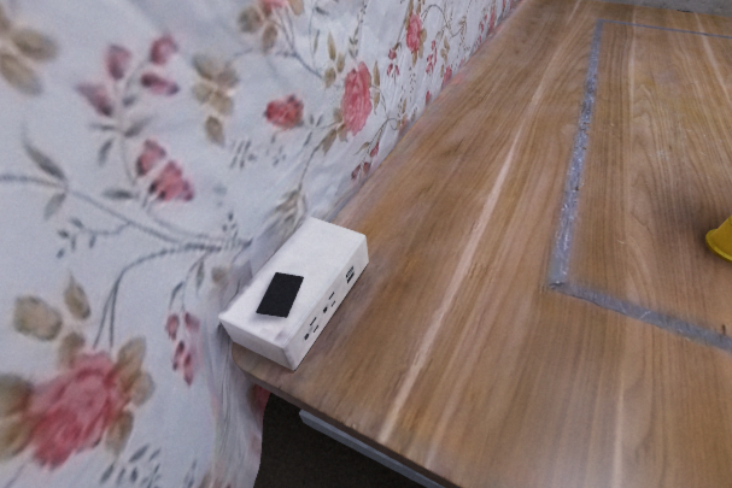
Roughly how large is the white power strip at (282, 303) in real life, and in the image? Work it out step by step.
Actual size ≈ 14.2 cm
Edge pixels: (251, 350), (336, 225)
Size in the image = sqrt((336 - 251)^2 + (350 - 225)^2) = 151 px
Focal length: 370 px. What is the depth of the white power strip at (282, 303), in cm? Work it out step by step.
Distance from the camera = focal length * actual size / size in the image = 370 * 14.2 / 151 = 34.8 cm
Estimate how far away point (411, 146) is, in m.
0.592
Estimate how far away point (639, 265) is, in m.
0.425
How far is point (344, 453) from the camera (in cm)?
104.5
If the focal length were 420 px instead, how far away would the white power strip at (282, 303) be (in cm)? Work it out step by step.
Distance from the camera = focal length * actual size / size in the image = 420 * 14.2 / 151 = 39.5 cm
